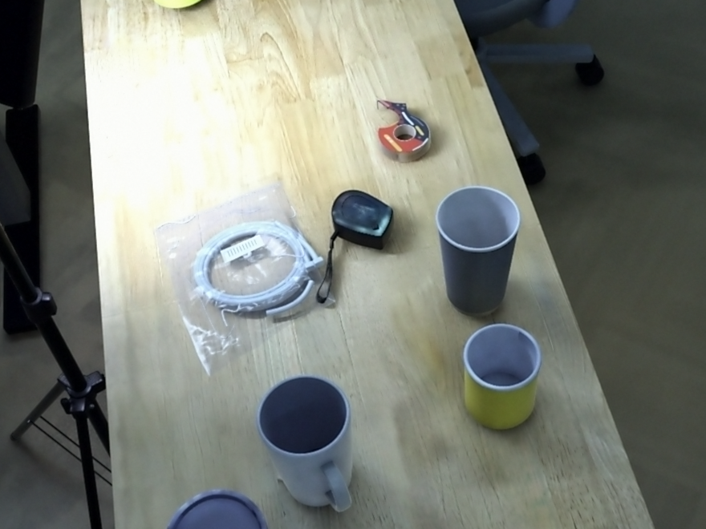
### Of the two, the tall grey cup seen at (479, 276) and the spot at (19, 224), which one is farther back?
the spot at (19, 224)

### Give the depth of the spot at (125, 506) relative to the camera. (in centimeters) Roughly is fine.
109 centimeters

### What's the depth of the yellow cup seen at (509, 402) in this frame (centimeters)? Roughly is fine.
106 centimeters

### Tell me the distance from the viewpoint to the white cup seen at (288, 419). (in centimeters) Roughly is fine.
106 centimeters

### How far does the spot at (558, 322) lie from the point of view of this shot (centimeters)? Roughly is fine.
118 centimeters

### What depth would a depth sensor at the camera report for the spot at (656, 464) (centimeters)? Roughly is fine.
183 centimeters

### depth from camera for the spot at (651, 341)
(in centimeters) Roughly is fine.
198 centimeters

### Distance, the white cup seen at (288, 419) to the tall grey cup seen at (479, 276) (centimeters)? Roughly is fine.
24 centimeters

